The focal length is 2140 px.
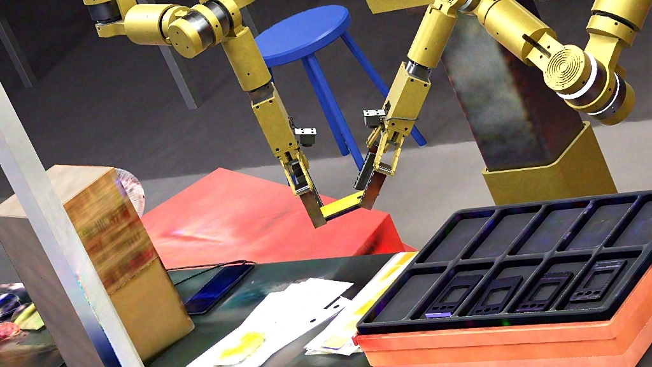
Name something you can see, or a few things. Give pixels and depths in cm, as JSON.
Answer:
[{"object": "dark blue smartphone", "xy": [202, 304], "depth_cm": 376.3}, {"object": "backing sheet", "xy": [343, 327], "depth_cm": 344.7}]

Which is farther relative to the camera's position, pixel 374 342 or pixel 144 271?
pixel 144 271

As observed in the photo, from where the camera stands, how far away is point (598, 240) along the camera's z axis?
3.173 metres

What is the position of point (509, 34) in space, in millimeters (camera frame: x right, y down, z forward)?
(282, -228, 3282)

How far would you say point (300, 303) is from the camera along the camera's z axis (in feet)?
11.839

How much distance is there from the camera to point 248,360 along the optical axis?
3.492m

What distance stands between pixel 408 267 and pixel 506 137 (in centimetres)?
46.0

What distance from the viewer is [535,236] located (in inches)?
128.85

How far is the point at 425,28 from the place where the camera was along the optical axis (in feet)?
11.110

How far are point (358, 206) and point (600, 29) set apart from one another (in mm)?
511

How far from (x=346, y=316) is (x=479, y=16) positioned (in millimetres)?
537

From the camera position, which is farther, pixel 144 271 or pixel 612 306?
pixel 144 271

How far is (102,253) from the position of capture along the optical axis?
11.748ft

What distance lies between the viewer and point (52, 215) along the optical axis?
3.388m

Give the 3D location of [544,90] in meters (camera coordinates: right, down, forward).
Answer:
(0.376, -0.161, 3.675)

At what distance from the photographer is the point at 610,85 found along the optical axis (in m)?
3.229

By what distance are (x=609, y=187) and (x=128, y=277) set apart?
869 millimetres

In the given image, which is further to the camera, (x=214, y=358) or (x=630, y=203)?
(x=214, y=358)
